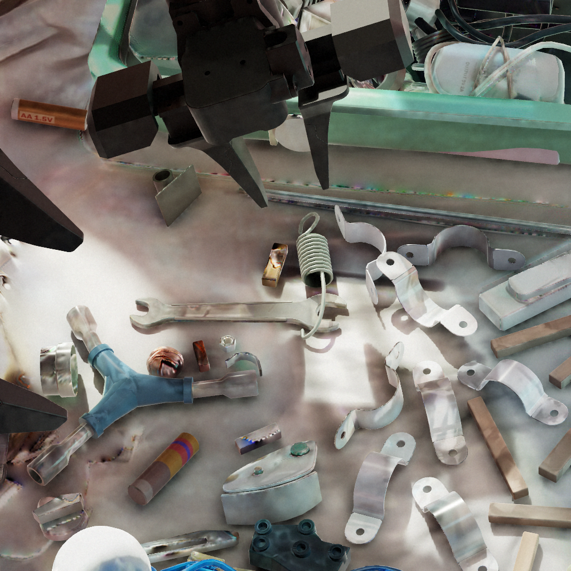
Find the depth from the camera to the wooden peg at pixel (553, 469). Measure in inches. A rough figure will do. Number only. 40
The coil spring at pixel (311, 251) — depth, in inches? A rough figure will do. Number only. 44
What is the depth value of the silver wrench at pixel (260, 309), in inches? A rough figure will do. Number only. 44
